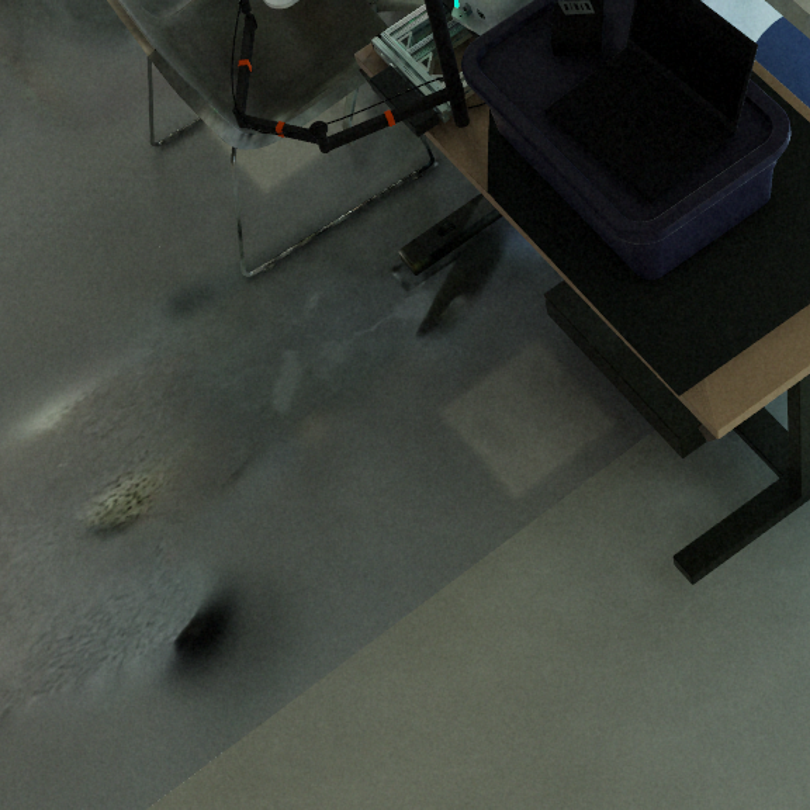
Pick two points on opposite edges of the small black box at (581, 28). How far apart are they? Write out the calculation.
Actual size ~ 10.3 cm
Endpoints: (551, 28), (604, 28)
Size in pixels = 604 - 551 = 53 px
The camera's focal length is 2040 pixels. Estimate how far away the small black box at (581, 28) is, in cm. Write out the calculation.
Distance = focal length * actual size / size in pixels = 2040 * 10.3 / 53 = 396.5 cm
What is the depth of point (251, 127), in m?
4.11
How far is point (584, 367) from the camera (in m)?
4.72
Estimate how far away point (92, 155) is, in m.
5.32
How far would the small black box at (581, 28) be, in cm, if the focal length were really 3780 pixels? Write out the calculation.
Distance = focal length * actual size / size in pixels = 3780 * 10.3 / 53 = 734.6 cm
